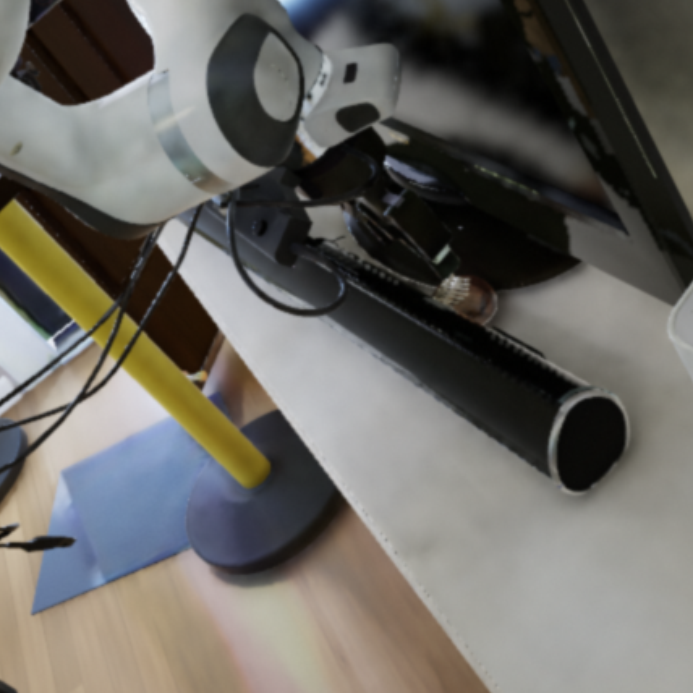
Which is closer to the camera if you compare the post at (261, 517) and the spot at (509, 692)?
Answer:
spot at (509, 692)
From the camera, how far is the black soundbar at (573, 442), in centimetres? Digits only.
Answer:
74.9
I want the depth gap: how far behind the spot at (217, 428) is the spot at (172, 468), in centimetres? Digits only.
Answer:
35.4
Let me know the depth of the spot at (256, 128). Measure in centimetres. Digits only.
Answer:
66.7
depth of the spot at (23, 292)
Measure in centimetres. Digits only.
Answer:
268.2
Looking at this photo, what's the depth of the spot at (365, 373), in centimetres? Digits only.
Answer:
101.0
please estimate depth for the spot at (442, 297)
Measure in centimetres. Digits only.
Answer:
98.9
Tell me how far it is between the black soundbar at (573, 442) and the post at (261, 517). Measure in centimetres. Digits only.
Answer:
115.9
